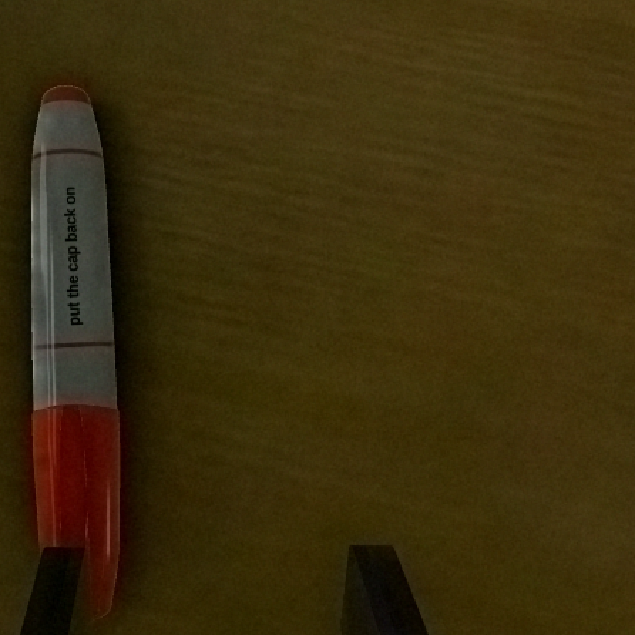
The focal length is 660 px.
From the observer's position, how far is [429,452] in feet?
0.624

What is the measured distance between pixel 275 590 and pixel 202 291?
0.082 metres

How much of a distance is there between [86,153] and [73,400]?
0.065m

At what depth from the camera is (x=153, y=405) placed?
0.579 feet

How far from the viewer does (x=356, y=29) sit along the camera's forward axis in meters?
0.193

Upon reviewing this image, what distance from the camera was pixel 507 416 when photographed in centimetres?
19.5

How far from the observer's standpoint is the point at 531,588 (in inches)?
7.62

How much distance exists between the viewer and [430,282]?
19.3cm

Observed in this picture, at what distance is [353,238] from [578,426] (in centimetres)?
7.9

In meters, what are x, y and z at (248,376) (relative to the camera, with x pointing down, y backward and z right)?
(0.016, -0.182, -0.021)

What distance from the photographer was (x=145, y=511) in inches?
6.88

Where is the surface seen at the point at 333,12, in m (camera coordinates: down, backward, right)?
(-0.089, -0.192, 0.003)

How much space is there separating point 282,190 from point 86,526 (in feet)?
0.337

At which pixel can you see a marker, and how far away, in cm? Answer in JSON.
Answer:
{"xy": [61, 227], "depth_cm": 15.9}

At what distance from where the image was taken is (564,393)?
198 mm
